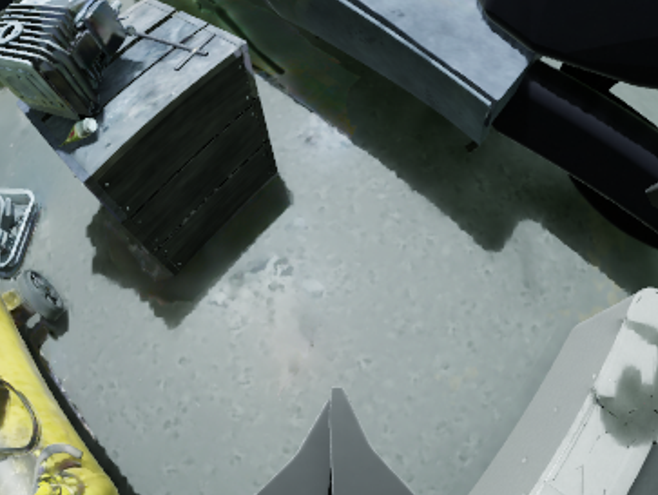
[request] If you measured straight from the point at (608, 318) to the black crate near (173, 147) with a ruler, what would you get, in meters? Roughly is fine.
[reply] It comes to 0.66 m.
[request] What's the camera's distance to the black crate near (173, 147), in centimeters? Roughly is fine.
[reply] Estimated at 56 cm.
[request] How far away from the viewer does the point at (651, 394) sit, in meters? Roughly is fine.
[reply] The point at (651, 394) sits about 0.41 m away.
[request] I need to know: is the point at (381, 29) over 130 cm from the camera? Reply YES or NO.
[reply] NO
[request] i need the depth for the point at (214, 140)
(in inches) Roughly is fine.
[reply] 25 in, roughly.
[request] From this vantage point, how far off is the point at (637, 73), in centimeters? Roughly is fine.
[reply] Roughly 41 cm from the viewpoint.
